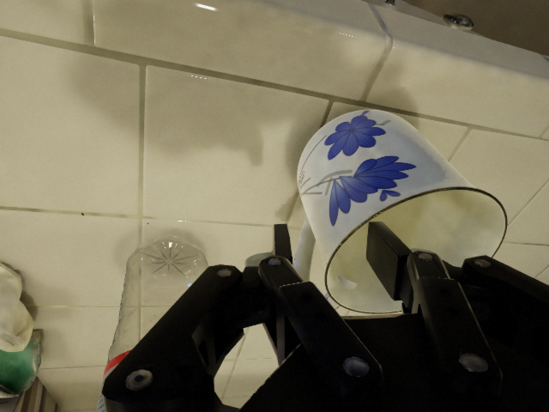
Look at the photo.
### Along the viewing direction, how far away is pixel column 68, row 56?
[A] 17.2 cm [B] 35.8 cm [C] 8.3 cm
A

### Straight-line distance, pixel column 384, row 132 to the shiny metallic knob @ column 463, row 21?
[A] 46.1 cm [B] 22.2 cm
B

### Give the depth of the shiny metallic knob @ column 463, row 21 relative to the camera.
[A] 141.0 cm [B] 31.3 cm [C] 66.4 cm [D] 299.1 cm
B

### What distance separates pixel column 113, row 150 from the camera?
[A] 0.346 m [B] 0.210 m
B

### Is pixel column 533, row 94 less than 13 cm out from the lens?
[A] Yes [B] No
B

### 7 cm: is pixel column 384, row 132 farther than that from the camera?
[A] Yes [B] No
A

